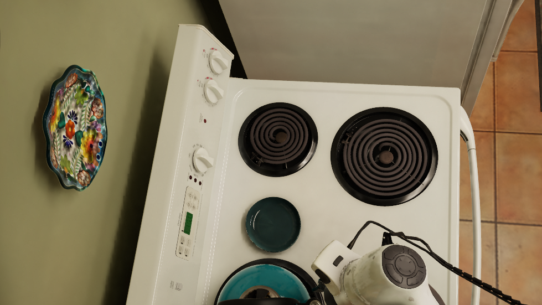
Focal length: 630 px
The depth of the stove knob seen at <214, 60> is 138 cm.
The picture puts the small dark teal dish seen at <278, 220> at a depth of 144 cm.
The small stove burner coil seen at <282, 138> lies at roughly 151 cm from the camera.
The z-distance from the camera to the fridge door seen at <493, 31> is 164 cm.
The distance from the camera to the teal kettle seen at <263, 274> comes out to 129 cm.
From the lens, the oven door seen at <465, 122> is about 153 cm away.
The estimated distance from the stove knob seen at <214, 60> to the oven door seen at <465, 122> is 63 cm.
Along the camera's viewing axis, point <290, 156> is 152 cm out.
